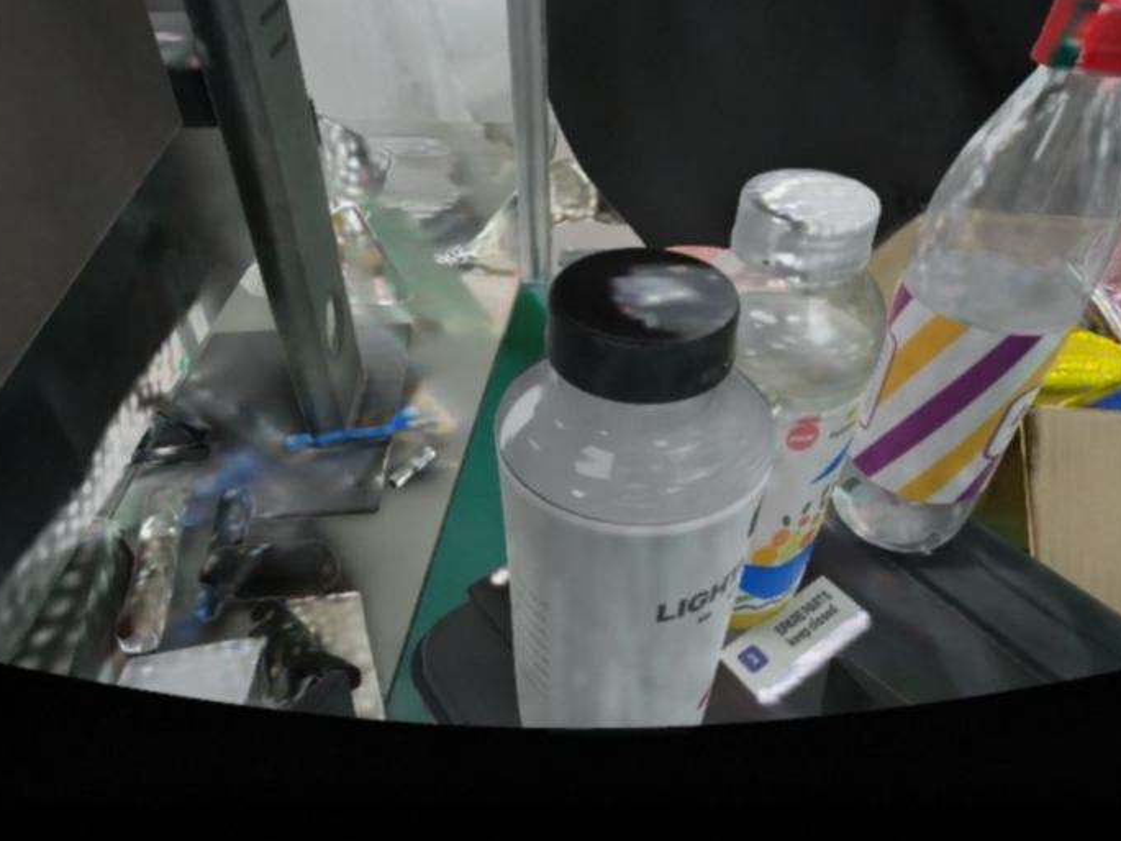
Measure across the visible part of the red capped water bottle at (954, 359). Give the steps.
Real size ≈ 19.2 cm
Endpoints: (865, 539), (1096, 77)
Apparent size = √((1096 - 865)² + (539 - 77)²) = 517 px
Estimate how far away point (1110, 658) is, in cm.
29.5
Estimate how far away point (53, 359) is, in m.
0.388
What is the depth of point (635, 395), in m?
0.142
